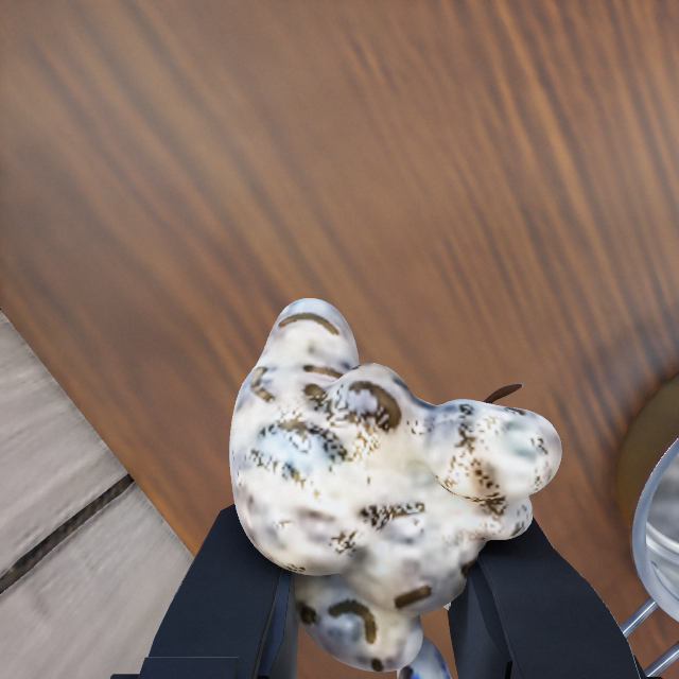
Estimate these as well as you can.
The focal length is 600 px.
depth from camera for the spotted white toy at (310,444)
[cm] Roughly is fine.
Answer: 8 centimeters
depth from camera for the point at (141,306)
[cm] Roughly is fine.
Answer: 18 centimeters
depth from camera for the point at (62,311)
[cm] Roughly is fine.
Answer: 18 centimeters
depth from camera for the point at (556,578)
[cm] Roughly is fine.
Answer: 8 centimeters
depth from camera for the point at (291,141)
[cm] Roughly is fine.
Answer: 16 centimeters
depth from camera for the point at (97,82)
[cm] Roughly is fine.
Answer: 16 centimeters
